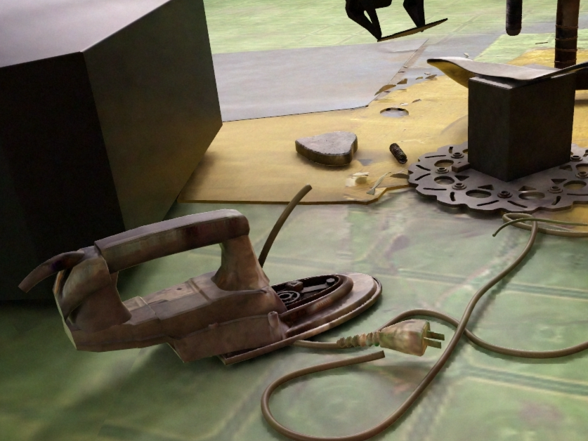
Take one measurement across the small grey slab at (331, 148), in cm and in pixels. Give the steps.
True size ≈ 9.5 cm
Opposite edges: (295, 148), (357, 148)
Apparent size = 357 - 295 = 62 px
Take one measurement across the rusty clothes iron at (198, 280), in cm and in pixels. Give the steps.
True size ≈ 12.2 cm
Opposite edges: (183, 216), (216, 355)
Apparent size = √((216 - 183)² + (355 - 216)²) = 143 px
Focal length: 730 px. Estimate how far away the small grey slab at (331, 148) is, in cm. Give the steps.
Distance from the camera = focal length × true size / apparent size = 730 × 9.5 / 62 = 111.9 cm
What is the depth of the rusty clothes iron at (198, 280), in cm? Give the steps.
Distance from the camera = focal length × true size / apparent size = 730 × 12.2 / 143 = 62.3 cm
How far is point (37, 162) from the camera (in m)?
0.640
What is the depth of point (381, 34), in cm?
104.1
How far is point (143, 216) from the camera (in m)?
0.774
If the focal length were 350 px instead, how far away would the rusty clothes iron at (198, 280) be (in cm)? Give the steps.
Distance from the camera = focal length × true size / apparent size = 350 × 12.2 / 143 = 29.9 cm
